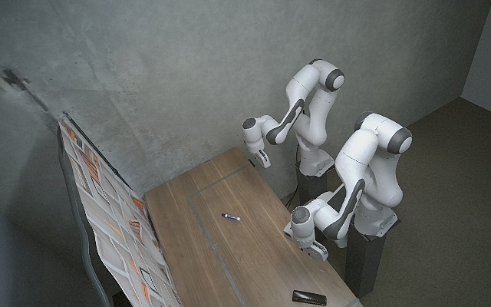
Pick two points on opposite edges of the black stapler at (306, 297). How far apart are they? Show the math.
True size: about 15.4 cm
Endpoints: (292, 295), (326, 300)
Apparent size = sqrt((326 - 292)^2 + (300 - 295)^2) = 34 px
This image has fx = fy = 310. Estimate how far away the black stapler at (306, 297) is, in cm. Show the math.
Depth = focal length * true size / apparent size = 310 * 15.4 / 34 = 140.4 cm
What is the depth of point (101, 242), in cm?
89.6
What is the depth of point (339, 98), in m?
2.492
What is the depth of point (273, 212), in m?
1.814
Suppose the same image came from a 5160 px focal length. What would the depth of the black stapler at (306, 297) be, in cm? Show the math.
Depth = focal length * true size / apparent size = 5160 * 15.4 / 34 = 2337.2 cm
